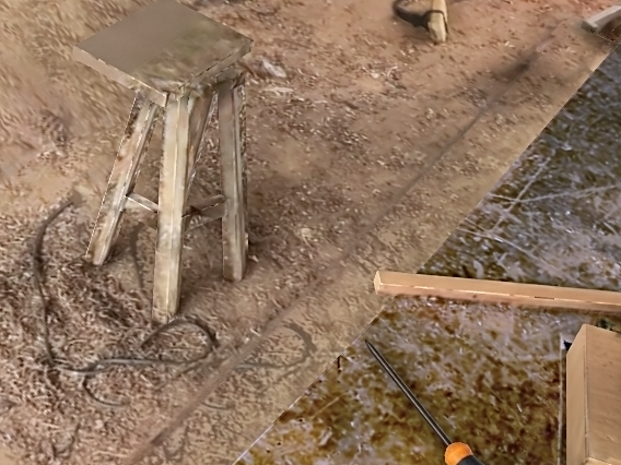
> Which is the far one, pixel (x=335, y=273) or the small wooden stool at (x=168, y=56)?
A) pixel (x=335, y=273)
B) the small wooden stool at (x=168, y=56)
A
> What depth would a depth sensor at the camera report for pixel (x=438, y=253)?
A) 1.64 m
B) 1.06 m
B
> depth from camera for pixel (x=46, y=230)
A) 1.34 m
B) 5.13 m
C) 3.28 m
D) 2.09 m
D
